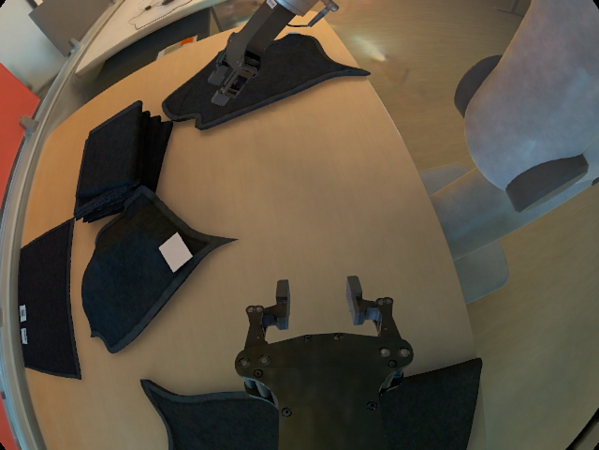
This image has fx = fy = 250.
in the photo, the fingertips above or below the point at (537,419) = above
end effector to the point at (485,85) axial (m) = 0.079
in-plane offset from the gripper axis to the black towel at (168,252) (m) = 0.174 to the left / 0.036 down
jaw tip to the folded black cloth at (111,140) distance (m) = 0.402
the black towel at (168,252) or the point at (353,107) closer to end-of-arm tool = black towel at (168,252)
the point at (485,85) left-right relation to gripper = right
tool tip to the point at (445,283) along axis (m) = 0.061
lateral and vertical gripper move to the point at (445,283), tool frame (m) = 0.155 to the right / 0.055 down
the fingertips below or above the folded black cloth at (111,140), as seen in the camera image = below
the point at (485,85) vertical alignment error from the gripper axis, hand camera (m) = 0.163 up
